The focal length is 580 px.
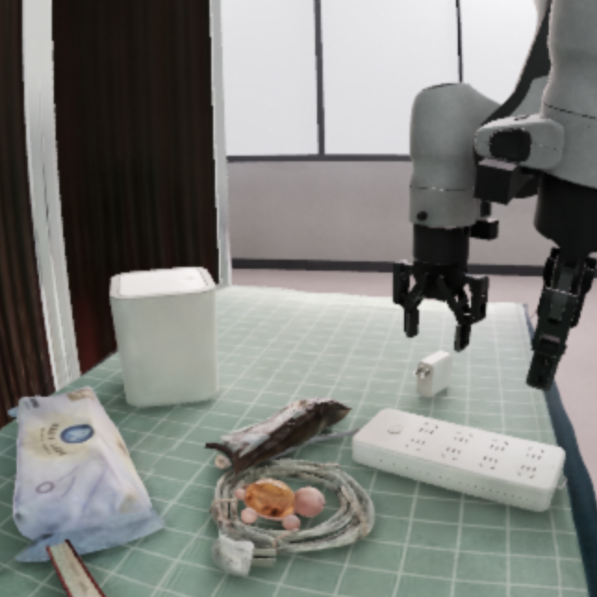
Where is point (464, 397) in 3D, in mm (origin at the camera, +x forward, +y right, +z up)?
(769, 230, -138)

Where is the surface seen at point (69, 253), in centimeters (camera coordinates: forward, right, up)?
(137.2, -57.7, 11.2)

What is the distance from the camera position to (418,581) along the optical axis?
1.458ft

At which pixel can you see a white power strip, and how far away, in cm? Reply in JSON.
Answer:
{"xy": [540, 471], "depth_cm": 53.5}

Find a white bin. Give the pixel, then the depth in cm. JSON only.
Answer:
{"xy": [149, 323], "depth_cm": 71.5}

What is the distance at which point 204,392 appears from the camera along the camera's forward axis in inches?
30.22

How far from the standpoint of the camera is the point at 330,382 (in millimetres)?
829

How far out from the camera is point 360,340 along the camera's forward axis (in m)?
0.988

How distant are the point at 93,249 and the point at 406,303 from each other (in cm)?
90.5

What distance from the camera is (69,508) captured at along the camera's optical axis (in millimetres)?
475

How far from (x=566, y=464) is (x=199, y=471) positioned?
0.416m

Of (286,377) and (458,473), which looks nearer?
(458,473)

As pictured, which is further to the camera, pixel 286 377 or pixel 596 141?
pixel 286 377

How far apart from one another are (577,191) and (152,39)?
1.195 meters

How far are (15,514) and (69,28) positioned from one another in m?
1.179

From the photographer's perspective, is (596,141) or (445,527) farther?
(445,527)

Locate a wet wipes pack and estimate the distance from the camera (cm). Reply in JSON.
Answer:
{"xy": [110, 499], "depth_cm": 49.8}

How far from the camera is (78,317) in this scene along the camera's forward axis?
1.423 metres

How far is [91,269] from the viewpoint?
139.5 cm

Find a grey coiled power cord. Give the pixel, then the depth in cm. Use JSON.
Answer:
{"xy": [234, 558], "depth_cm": 45.0}

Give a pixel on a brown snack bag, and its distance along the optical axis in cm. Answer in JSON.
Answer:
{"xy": [251, 445], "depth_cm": 60.5}

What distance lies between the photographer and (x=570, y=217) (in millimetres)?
367
